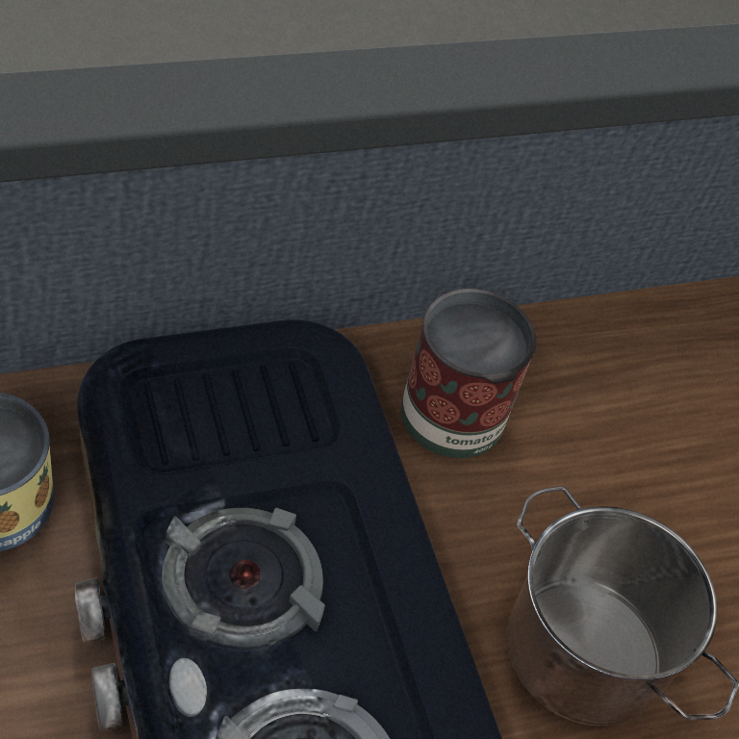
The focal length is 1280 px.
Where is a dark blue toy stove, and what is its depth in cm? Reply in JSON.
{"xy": [320, 572], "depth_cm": 62.4}
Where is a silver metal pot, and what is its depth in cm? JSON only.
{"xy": [592, 629], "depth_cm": 67.9}
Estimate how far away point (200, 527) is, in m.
0.62
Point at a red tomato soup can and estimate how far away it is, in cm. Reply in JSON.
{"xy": [469, 419], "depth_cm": 70.7}
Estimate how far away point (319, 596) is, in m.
0.62
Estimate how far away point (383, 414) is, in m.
0.69
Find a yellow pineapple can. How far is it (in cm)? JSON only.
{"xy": [16, 507], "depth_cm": 63.5}
